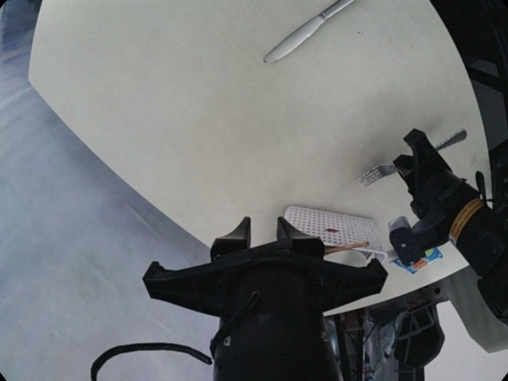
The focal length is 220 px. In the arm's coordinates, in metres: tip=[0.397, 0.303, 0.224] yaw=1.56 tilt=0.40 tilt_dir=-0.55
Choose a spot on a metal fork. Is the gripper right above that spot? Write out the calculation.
Metal fork: pixel (383, 172)
Going straight down, the gripper lands at: (282, 144)
Gap right in the image ≈ 0.170 m
Gap up in the image ≈ -0.008 m
Image right, in the arm's axes = (cos(yaw), sin(yaw)) = (cos(1.56), sin(1.56)) = (0.011, 1.000)
Image up, in the arm's axes = (-sin(yaw), cos(yaw)) = (-1.000, 0.011)
Move = gap right · image right + gap up · image up = 0.170 · (0.011, 1.000) + (-0.008) · (-1.000, 0.011) = (0.010, 0.170) m
New position = tip + move = (0.397, 0.303) + (0.010, 0.170) = (0.407, 0.473) m
Length of the move = √(0.010² + 0.170²) = 0.170 m
Lined up (within 0.02 m)? 0.170 ≥ 0.02, so no
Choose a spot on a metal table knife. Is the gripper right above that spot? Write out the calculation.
Metal table knife: pixel (286, 48)
Going straight down, the gripper lands at: (282, 144)
Gap right in the image ≈ -0.003 m
Gap up in the image ≈ 0.152 m
Image right, in the arm's axes = (cos(yaw), sin(yaw)) = (cos(1.56), sin(1.56)) = (0.011, 1.000)
Image up, in the arm's axes = (-sin(yaw), cos(yaw)) = (-1.000, 0.011)
Move = gap right · image right + gap up · image up = -0.003 · (0.011, 1.000) + 0.152 · (-1.000, 0.011) = (-0.152, -0.001) m
New position = tip + move = (0.397, 0.303) + (-0.152, -0.001) = (0.245, 0.302) m
Length of the move = √((-0.152)² + (-0.001)²) = 0.152 m
Lined up (within 0.02 m)? 0.152 ≥ 0.02, so no
